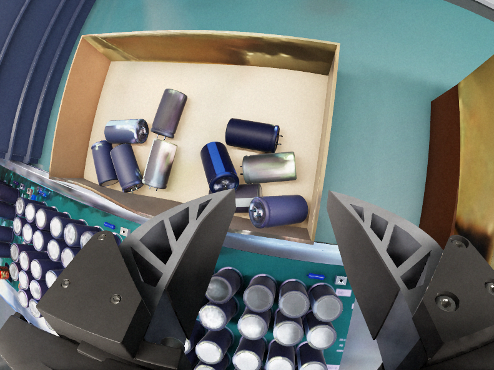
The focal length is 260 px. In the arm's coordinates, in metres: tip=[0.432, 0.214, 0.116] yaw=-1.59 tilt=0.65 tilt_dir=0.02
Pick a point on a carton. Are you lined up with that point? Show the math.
Carton: pixel (479, 205)
Going straight down, the gripper lands at: (283, 222)
Error right in the image ≈ 0.193 m
Error up in the image ≈ 0.003 m
Image right, in the arm's axes = (cos(yaw), sin(yaw)) = (cos(-1.59), sin(-1.59)) = (-0.019, -1.000)
Image up, in the arm's axes = (-sin(yaw), cos(yaw)) = (1.000, -0.019)
Move = error right · image right + error up · image up = 0.193 · (-0.019, -1.000) + 0.003 · (1.000, -0.019) = (-0.001, -0.193) m
New position = tip + move = (0.432, 0.214) + (-0.001, -0.193) = (0.431, 0.021) m
Distance to move = √((-0.001)² + (-0.193)²) = 0.193 m
Lined up (within 0.02 m)? 0.193 ≥ 0.02, so no
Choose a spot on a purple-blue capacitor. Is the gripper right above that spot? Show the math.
Purple-blue capacitor: pixel (283, 211)
Going straight down, the gripper lands at: (283, 222)
Error right in the image ≈ 0.000 m
Error up in the image ≈ 0.012 m
Image right, in the arm's axes = (cos(yaw), sin(yaw)) = (cos(-1.59), sin(-1.59)) = (-0.019, -1.000)
Image up, in the arm's axes = (-sin(yaw), cos(yaw)) = (1.000, -0.019)
Move = error right · image right + error up · image up = 0.000 · (-0.019, -1.000) + 0.012 · (1.000, -0.019) = (0.012, 0.000) m
New position = tip + move = (0.432, 0.214) + (0.012, 0.000) = (0.444, 0.214) m
Distance to move = √(0.012² + 0.000²) = 0.012 m
Lined up (within 0.02 m)? 0.012 < 0.02, so yes
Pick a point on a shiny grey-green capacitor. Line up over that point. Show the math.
Shiny grey-green capacitor: pixel (276, 172)
Going straight down, the gripper lands at: (283, 222)
Error right in the image ≈ -0.008 m
Error up in the image ≈ 0.057 m
Image right, in the arm's axes = (cos(yaw), sin(yaw)) = (cos(-1.59), sin(-1.59)) = (-0.019, -1.000)
Image up, in the arm's axes = (-sin(yaw), cos(yaw)) = (1.000, -0.019)
Move = error right · image right + error up · image up = -0.008 · (-0.019, -1.000) + 0.057 · (1.000, -0.019) = (0.057, 0.007) m
New position = tip + move = (0.432, 0.214) + (0.057, 0.007) = (0.489, 0.221) m
Distance to move = √(0.057² + 0.007²) = 0.057 m
Already lined up (within 0.02 m)? 0.057 ≥ 0.02, so no
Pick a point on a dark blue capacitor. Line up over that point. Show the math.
Dark blue capacitor: pixel (215, 175)
Going straight down, the gripper lands at: (283, 222)
Error right in the image ≈ -0.073 m
Error up in the image ≈ 0.049 m
Image right, in the arm's axes = (cos(yaw), sin(yaw)) = (cos(-1.59), sin(-1.59)) = (-0.019, -1.000)
Image up, in the arm's axes = (-sin(yaw), cos(yaw)) = (1.000, -0.019)
Move = error right · image right + error up · image up = -0.073 · (-0.019, -1.000) + 0.049 · (1.000, -0.019) = (0.050, 0.072) m
New position = tip + move = (0.432, 0.214) + (0.050, 0.072) = (0.482, 0.286) m
Distance to move = √(0.050² + 0.072²) = 0.088 m
Already lined up (within 0.02 m)? 0.088 ≥ 0.02, so no
